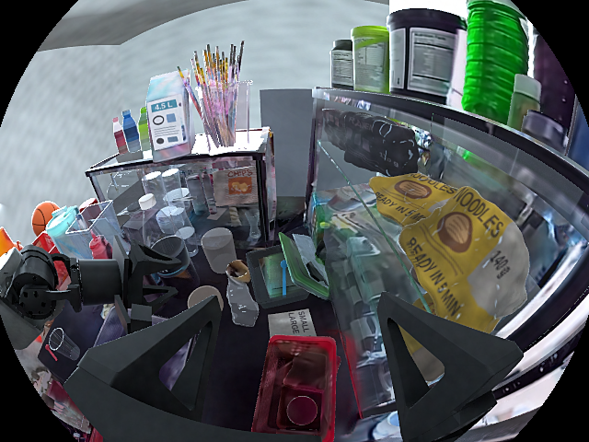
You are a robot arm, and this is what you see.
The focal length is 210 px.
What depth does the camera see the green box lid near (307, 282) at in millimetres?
425 mm
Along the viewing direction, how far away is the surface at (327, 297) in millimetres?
442 mm
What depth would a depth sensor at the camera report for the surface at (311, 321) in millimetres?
425 mm
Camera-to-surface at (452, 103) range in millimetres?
177 mm
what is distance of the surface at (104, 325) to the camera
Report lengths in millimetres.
302 mm
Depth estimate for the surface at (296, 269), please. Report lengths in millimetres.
431 mm
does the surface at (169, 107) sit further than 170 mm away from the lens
yes
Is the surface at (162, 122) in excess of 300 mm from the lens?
yes
